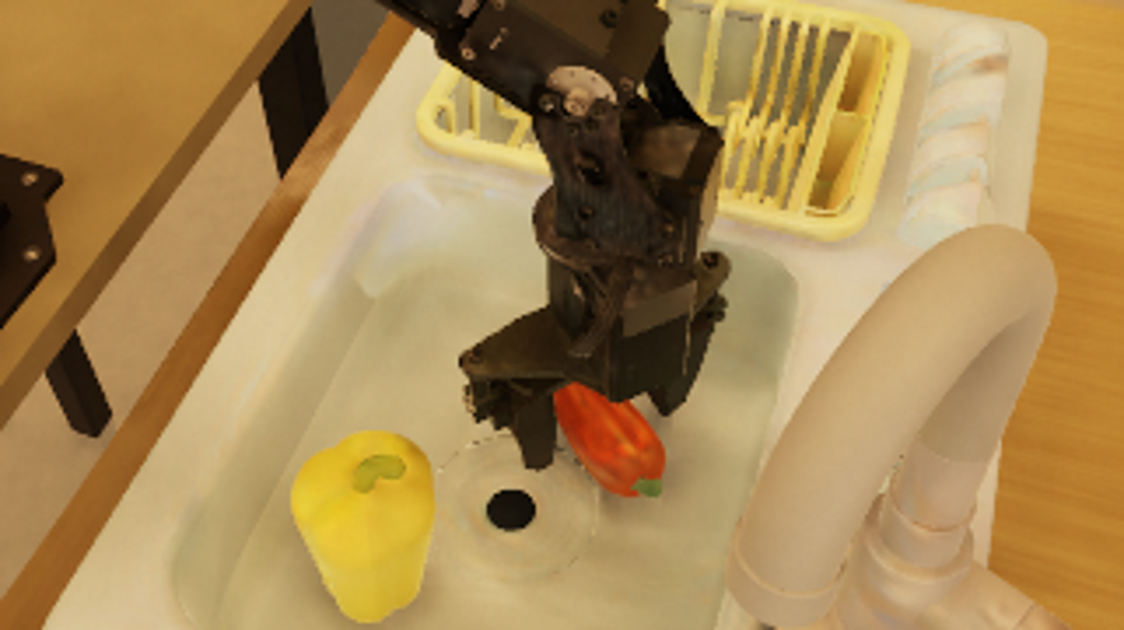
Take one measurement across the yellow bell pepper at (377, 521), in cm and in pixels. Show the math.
Real span ≈ 4.2 cm
Endpoints: (312, 552), (433, 495)
Apparent span = √((433 − 312)² + (552 − 495)²) = 134 px
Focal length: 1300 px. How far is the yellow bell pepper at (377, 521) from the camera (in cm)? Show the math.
Depth = focal length × real span / apparent span = 1300 × 4.2 / 134 = 40.7 cm
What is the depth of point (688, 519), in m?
0.471
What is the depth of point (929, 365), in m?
0.223
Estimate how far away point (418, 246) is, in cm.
54.5
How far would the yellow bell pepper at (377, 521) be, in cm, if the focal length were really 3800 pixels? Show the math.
Depth = focal length × real span / apparent span = 3800 × 4.2 / 134 = 119.1 cm
